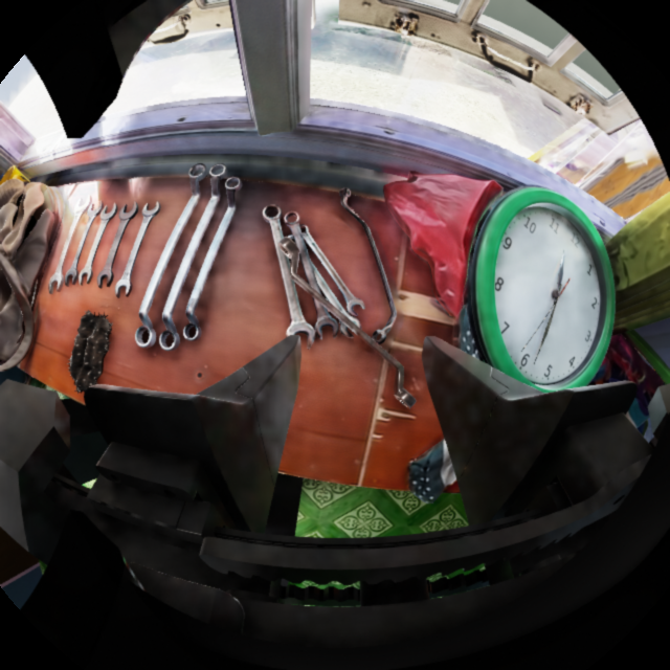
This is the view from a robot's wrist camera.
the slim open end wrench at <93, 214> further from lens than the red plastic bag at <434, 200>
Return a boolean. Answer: True
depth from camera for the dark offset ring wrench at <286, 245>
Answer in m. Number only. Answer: 0.282
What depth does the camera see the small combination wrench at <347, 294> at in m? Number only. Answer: 0.306
